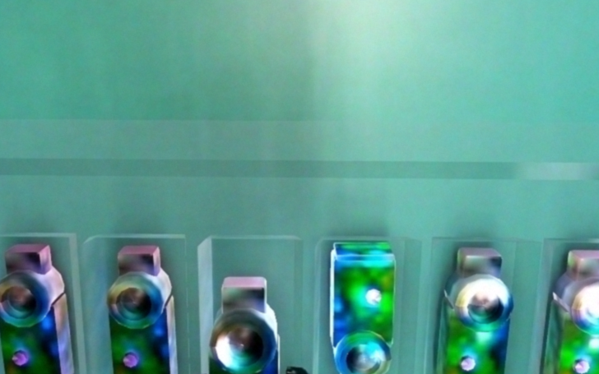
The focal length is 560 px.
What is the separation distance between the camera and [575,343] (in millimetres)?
120

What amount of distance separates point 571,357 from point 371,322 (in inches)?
1.69

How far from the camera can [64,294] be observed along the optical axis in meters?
0.122

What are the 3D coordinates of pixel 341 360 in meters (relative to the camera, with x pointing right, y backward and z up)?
(0.009, -0.117, -0.036)

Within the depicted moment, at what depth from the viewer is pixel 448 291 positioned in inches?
4.76

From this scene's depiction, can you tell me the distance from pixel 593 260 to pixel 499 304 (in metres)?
0.021

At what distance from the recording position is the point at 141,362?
0.119 metres

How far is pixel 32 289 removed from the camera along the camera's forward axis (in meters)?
0.113

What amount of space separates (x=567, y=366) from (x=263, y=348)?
2.66 inches

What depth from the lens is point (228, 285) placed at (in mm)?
100

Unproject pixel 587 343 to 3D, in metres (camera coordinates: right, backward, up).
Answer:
(0.060, -0.120, -0.033)

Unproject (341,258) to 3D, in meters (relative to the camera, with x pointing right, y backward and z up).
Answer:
(0.008, -0.113, -0.015)

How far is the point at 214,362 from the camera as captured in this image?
0.329 ft

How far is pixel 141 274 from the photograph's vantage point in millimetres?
114

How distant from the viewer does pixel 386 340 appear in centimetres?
11.9
